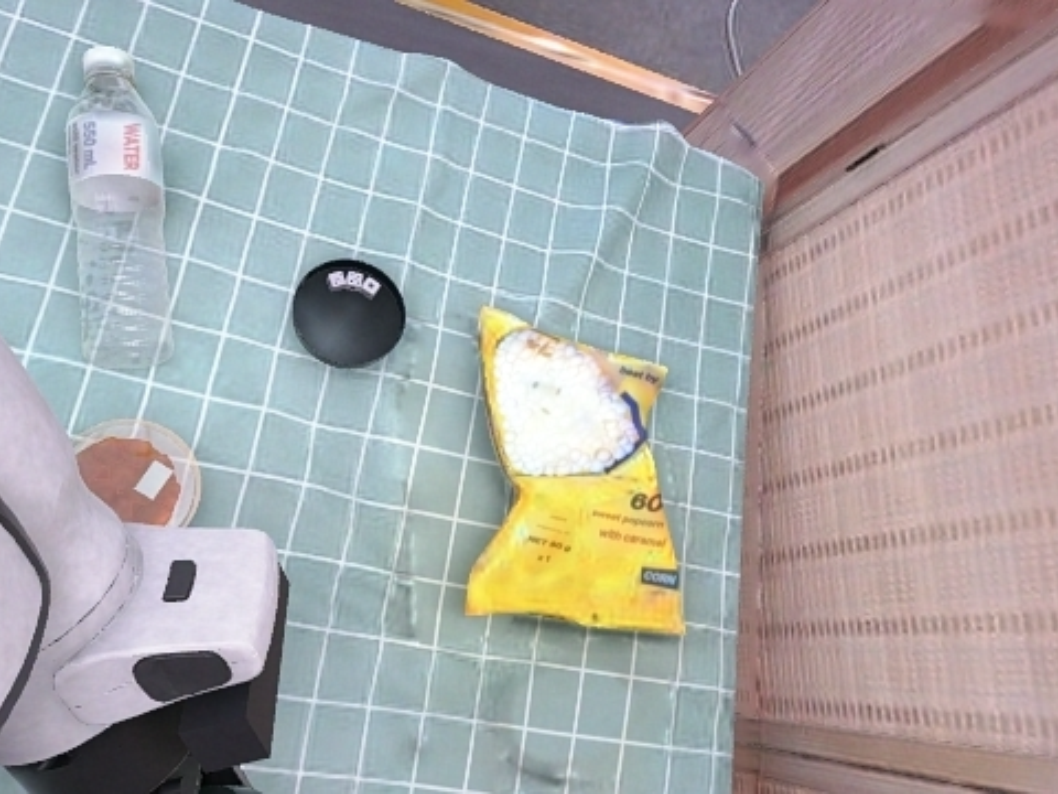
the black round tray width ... 3 inches
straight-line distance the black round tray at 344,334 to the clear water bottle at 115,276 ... 6 inches
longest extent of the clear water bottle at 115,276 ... 8 inches
